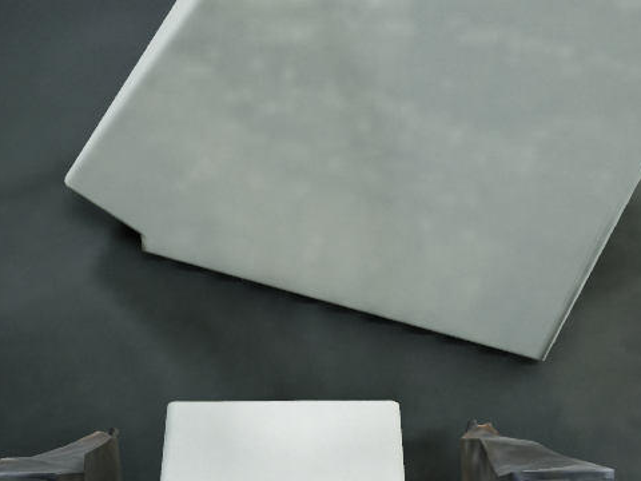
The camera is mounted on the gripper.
<question>How much farther from the viewer is the point at (215, 242) than the point at (521, 452)?</question>
<answer>4.6 cm.</answer>
<question>Depth check: which is nearer the camera, the point at (242, 285) or the point at (385, 187)?</question>
<answer>The point at (385, 187).</answer>
<question>In this picture, how far from the camera is the point at (460, 38)?</question>
<answer>11.8 cm.</answer>
<question>So how far away from us is the point at (534, 62) in this picture?</question>
<answer>11.8 cm.</answer>
<question>Could you work out the distance between the point at (534, 62) and the point at (460, 38)?</question>
<answer>1.1 cm.</answer>
<question>How far is the point at (521, 452) away from the point at (385, 187)?</question>
<answer>5.0 cm.</answer>
<question>Determine the distance from the point at (442, 79) to the point at (242, 285).</question>
<answer>8.2 cm.</answer>
